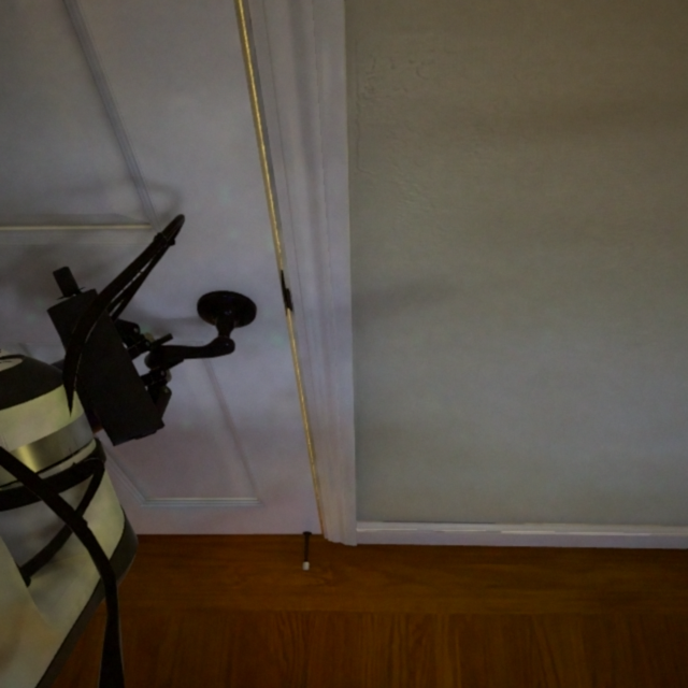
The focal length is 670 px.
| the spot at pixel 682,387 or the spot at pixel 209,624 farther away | The spot at pixel 209,624. |
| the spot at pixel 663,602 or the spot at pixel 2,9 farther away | The spot at pixel 663,602. |
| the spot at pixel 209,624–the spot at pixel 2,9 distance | 1.26 meters. |
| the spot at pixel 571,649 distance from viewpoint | 1.38 meters. |
